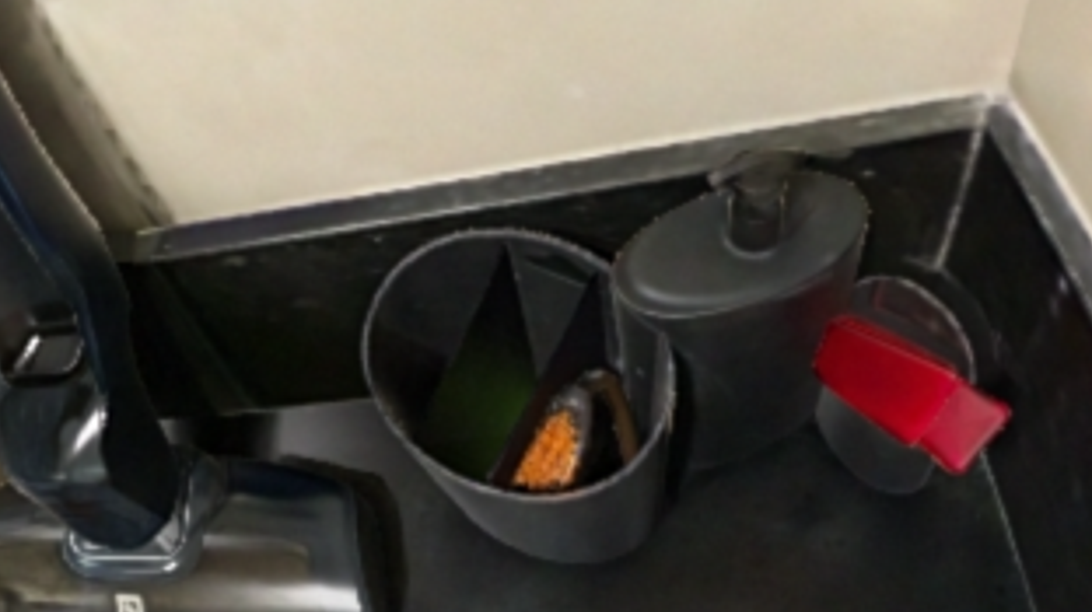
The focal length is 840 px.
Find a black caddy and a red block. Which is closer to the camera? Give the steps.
Black caddy: pixel (460, 403), depth ≈ 36.8 cm
Red block: pixel (932, 400), depth ≈ 31.5 cm
Depths: 31.5 < 36.8
Answer: red block
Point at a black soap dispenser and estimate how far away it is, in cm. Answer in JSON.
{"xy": [775, 288], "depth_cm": 31.5}
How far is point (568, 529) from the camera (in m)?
0.343
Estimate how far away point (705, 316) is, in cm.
31.4
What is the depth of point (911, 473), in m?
0.365
